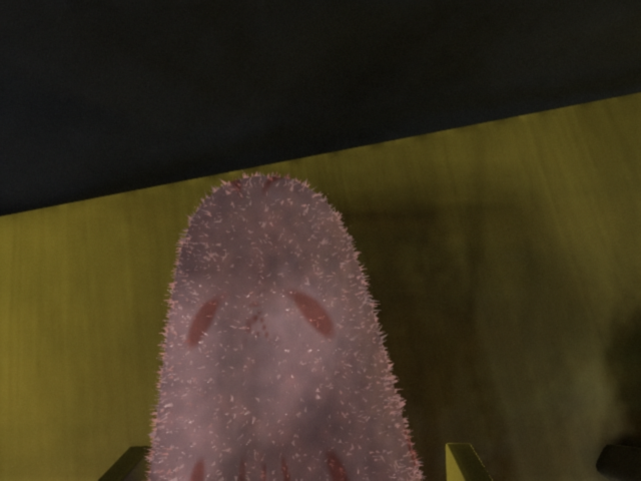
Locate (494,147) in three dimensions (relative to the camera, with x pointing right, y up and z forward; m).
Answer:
(0.091, 0.048, 0.241)

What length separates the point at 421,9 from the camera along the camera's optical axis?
17.4 centimetres

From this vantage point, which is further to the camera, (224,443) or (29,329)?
(29,329)

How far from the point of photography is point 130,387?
220mm

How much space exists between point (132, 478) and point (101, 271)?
136 mm

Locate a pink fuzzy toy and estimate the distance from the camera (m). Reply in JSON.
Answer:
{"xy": [269, 303], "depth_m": 0.101}

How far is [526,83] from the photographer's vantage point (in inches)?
9.87

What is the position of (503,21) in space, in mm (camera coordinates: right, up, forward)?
(75, 90, 190)

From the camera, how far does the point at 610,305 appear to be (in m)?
0.218

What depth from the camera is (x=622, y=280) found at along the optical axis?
22.0 centimetres

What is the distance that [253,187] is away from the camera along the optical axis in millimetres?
110

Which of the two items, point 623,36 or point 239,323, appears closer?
point 239,323

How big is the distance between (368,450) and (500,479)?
13.3cm

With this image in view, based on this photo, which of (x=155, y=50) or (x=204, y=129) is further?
(x=204, y=129)

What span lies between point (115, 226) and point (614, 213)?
0.830 feet

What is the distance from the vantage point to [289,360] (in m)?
0.100

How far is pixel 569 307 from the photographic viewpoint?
21.8 centimetres

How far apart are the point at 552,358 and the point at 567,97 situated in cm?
15.8
